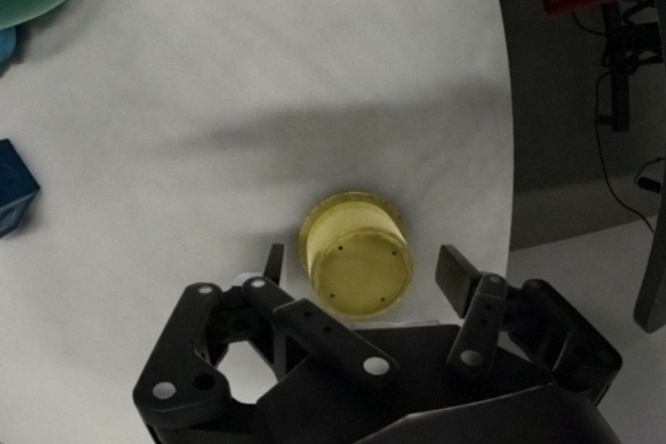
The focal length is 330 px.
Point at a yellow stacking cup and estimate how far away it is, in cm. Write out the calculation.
Pixel: (341, 214)
Endpoints: (333, 196), (381, 313)
Size in pixels = sqrt((381 - 333)^2 + (313 - 196)^2) = 126 px
True size: about 6.9 cm
Depth = focal length * true size / size in pixels = 330 * 6.9 / 126 = 18.1 cm
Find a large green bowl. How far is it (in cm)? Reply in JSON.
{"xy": [26, 1], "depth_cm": 9.7}
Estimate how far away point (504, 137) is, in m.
0.19
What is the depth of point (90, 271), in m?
0.21
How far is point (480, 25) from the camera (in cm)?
16.3
